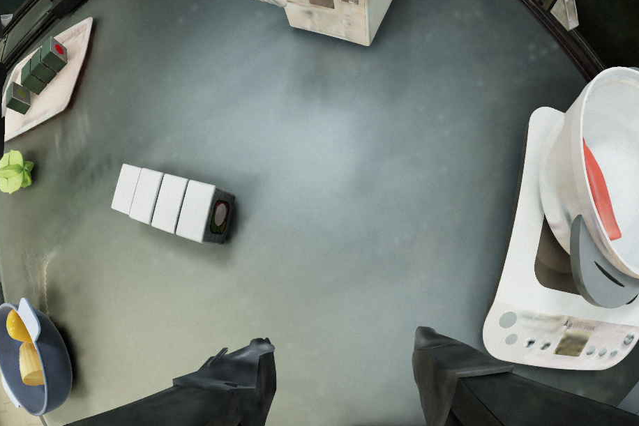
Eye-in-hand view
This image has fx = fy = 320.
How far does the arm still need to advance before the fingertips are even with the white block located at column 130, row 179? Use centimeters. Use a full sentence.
Measured along the approach axis, the fingertips are short of the white block located at column 130, row 179 by 12.6 cm.
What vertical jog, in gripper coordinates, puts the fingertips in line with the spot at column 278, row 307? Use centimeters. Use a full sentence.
The up/down offset of the spot at column 278, row 307 from the tool axis, in the gripper's own frame, is 7.1 cm down.
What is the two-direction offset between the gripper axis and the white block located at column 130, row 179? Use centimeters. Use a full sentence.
Aligning the claw with the white block located at column 130, row 179 in the gripper's frame takes 15.6 cm to the left and 1.8 cm up.
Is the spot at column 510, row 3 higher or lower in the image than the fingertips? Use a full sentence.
The spot at column 510, row 3 is higher in the image.
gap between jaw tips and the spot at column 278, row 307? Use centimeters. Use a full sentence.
From the fingertips, the distance to the spot at column 278, row 307 comes to 14.2 cm.
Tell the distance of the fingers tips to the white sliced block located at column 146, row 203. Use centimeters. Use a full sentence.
Distance from the claw tips to the white sliced block located at column 146, row 203 is estimated at 17.9 cm.
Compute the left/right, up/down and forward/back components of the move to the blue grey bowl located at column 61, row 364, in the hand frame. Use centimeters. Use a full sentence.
To land the fingertips on the blue grey bowl located at column 61, row 364, translate the gripper 25.8 cm to the left, 14.6 cm down and 6.5 cm forward.
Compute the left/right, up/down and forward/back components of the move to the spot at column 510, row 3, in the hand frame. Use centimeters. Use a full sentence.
The gripper-frame move from the fingertips to the spot at column 510, row 3 is 17.4 cm to the right, 18.0 cm up and 21.7 cm forward.
